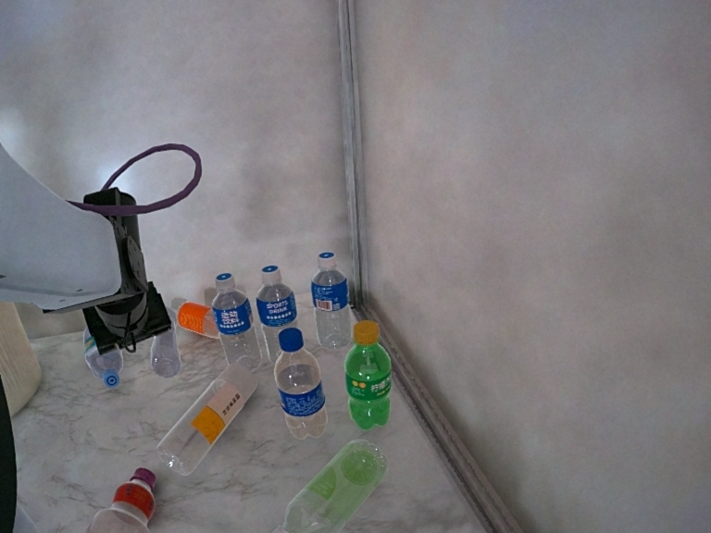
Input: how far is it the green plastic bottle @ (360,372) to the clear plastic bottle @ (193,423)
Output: 23.0 centimeters.
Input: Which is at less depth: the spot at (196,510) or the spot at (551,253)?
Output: The spot at (551,253).
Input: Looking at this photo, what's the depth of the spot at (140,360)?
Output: 61.8 centimeters.
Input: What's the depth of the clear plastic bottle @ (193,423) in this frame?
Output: 41.6 centimeters.
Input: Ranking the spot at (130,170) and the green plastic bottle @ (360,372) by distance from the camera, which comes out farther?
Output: The spot at (130,170).
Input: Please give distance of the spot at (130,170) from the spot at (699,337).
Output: 84.6 centimeters.
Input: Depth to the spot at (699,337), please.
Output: 14.9 centimeters.
